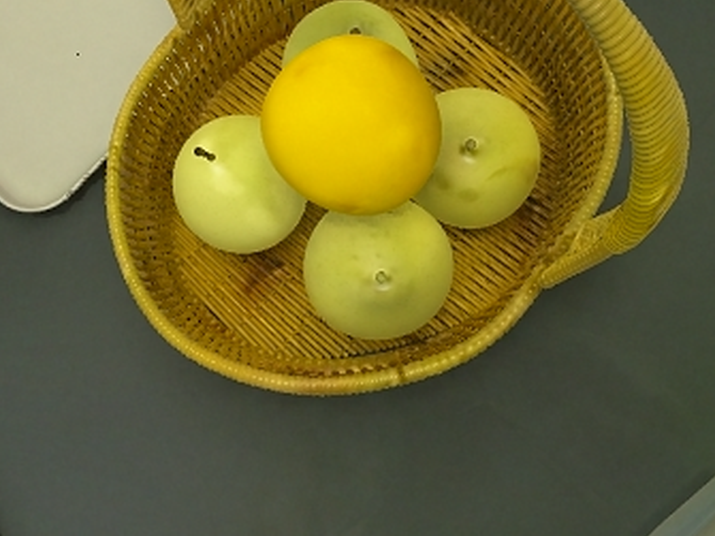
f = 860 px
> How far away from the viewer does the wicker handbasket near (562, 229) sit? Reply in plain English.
The distance between the lens and the wicker handbasket near (562, 229) is 0.430 m.
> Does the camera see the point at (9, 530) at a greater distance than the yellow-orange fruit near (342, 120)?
Yes
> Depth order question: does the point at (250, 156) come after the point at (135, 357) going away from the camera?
No
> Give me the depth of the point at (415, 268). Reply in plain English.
From the viewpoint of this photo, the point at (415, 268) is 0.401 m away.
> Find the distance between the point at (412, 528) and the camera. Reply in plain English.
The camera sees the point at (412, 528) at a depth of 0.461 m.
